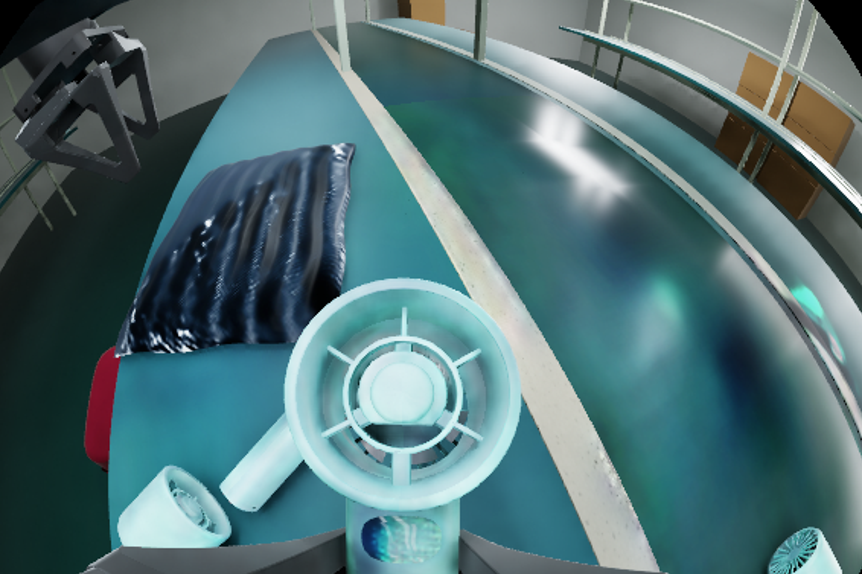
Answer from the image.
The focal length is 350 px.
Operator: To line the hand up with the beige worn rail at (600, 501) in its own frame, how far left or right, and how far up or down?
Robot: Right 0.114 metres, then down 0.033 metres
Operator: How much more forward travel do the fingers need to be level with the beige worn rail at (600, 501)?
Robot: Approx. 0.085 metres
